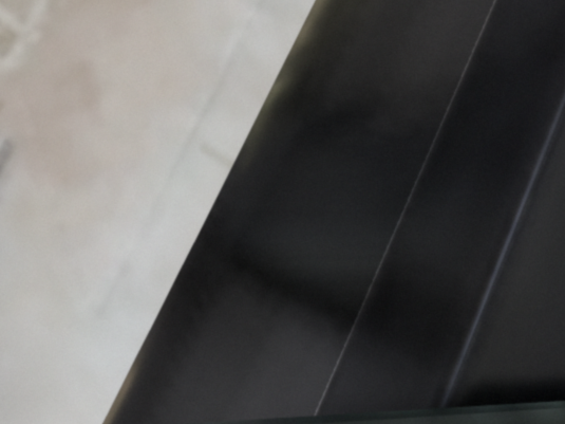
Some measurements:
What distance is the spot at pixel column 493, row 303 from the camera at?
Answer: It's about 0.090 m away.
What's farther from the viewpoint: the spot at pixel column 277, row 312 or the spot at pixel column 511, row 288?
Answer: That's the spot at pixel column 277, row 312.
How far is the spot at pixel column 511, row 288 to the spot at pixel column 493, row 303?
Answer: Around 0.002 m.
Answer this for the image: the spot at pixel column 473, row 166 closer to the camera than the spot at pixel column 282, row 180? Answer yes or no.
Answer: yes
